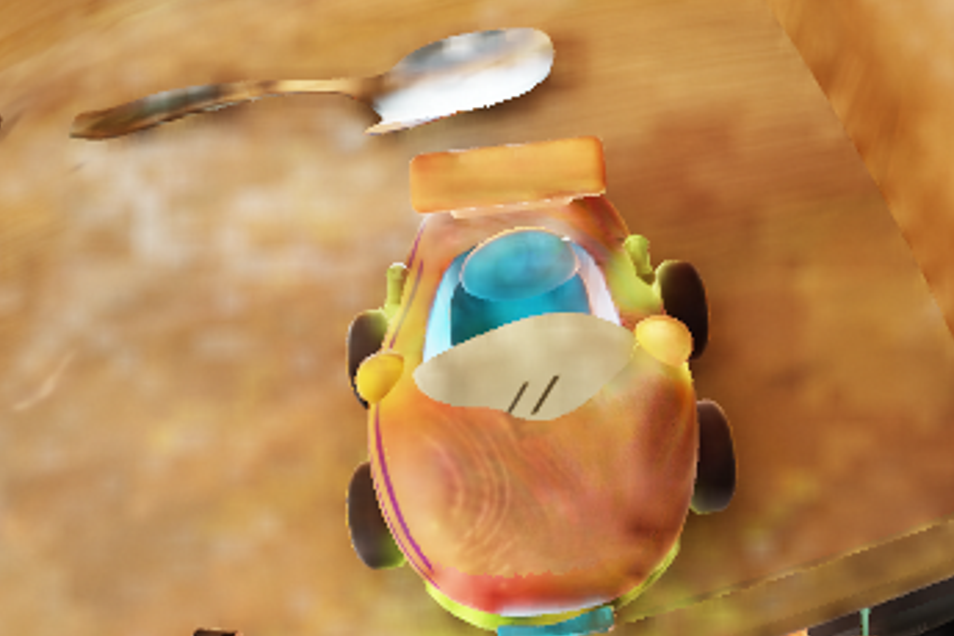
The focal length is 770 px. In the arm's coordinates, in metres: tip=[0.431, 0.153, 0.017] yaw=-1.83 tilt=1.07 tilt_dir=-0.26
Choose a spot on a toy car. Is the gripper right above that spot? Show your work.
Toy car: pixel (535, 526)
Spot straight below the gripper: (554, 631)
Error right in the image ~ -0.001 m
Error up in the image ~ 0.017 m
Image right, in the arm's axes = (cos(yaw), sin(yaw)) = (cos(-1.83), sin(-1.83)) = (-0.256, -0.967)
Image up, in the arm's axes = (-sin(yaw), cos(yaw)) = (0.967, -0.256)
Move = error right * image right + error up * image up = -0.001 * (-0.256, -0.967) + 0.017 * (0.967, -0.256) = (0.017, -0.003) m
New position = tip + move = (0.431, 0.153) + (0.017, -0.003) = (0.448, 0.150) m
Length of the move = sqrt(0.017**2 + (-0.003)**2) = 0.017 m
Lined up (within 0.02 m)? 0.017 < 0.02, so yes
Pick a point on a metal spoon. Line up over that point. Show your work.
Metal spoon: pixel (402, 98)
Spot straight below the gripper: (554, 631)
Error right in the image ~ -0.059 m
Error up in the image ~ 0.183 m
Image right, in the arm's axes = (cos(yaw), sin(yaw)) = (cos(-1.83), sin(-1.83)) = (-0.256, -0.967)
Image up, in the arm's axes = (-sin(yaw), cos(yaw)) = (0.967, -0.256)
Move = error right * image right + error up * image up = -0.059 * (-0.256, -0.967) + 0.183 * (0.967, -0.256) = (0.192, 0.010) m
New position = tip + move = (0.431, 0.153) + (0.192, 0.010) = (0.623, 0.163) m
Length of the move = sqrt(0.192**2 + 0.010**2) = 0.192 m
Already lined up (within 0.02 m)? 0.192 >= 0.02, so no
